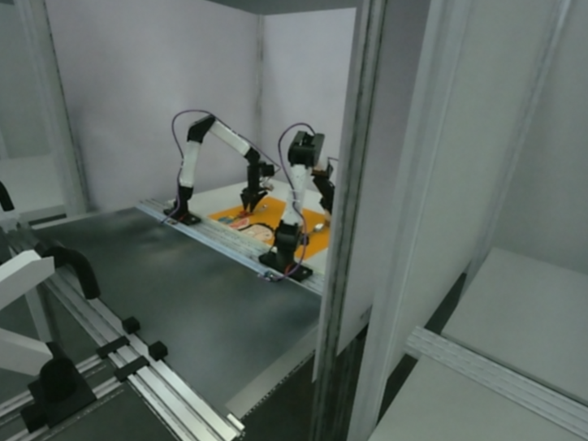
<question>What is the distance between the camera and the spot at (87, 168), in m? Tell me briefly.</question>
<answer>Roughly 1.39 m.</answer>
<question>Looking at this photo, what's the depth of the spot at (238, 98), in m? Tell me briefly.</question>
<answer>1.91 m from the camera.</answer>
<question>Length of the straight line joining the spot at (14, 236) and the spot at (198, 247), in m? Tell me briefly.</question>
<answer>It's about 0.68 m.</answer>
